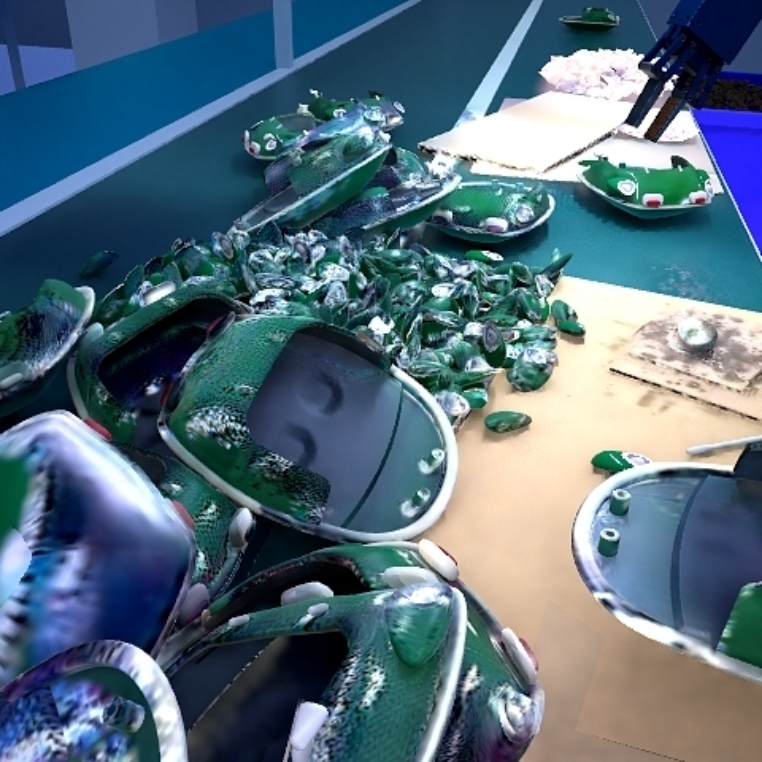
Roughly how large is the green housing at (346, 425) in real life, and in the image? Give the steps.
Physical size ~ 18.0 cm
Endpoints: (182, 371), (458, 463)
Size in pixels = sqrt((458 - 182)**2 + (463 - 371)**2) = 291 px
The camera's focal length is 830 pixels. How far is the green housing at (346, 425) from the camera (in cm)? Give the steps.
Depth = focal length * physical size / size in pixels = 830 * 18.0 / 291 = 51.3 cm
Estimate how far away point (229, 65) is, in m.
1.832
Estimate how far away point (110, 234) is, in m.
0.919
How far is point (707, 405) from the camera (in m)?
0.634
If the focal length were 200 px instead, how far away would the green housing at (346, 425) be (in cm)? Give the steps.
Depth = focal length * physical size / size in pixels = 200 * 18.0 / 291 = 12.4 cm
